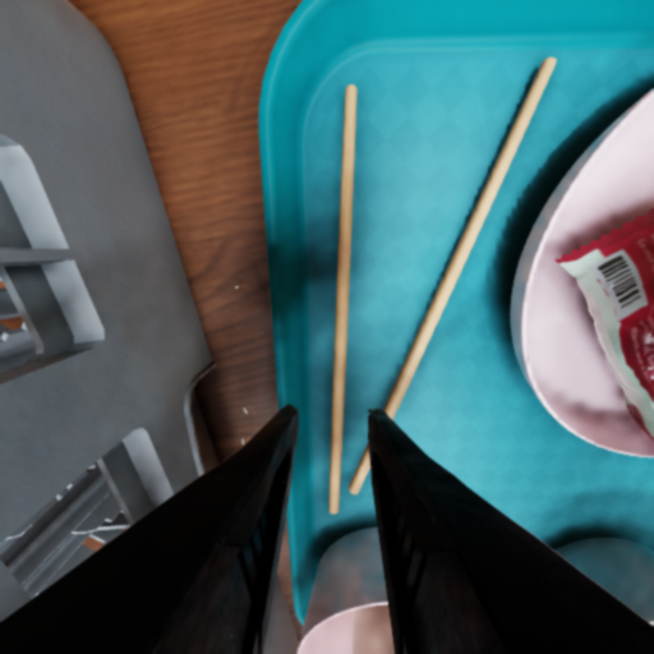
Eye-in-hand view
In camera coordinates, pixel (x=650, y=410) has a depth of 115 millimeters.
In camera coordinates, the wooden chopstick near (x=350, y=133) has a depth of 103 millimeters.
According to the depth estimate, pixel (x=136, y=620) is 27 millimeters from the camera.
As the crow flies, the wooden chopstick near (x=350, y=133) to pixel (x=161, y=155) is 91 millimeters.
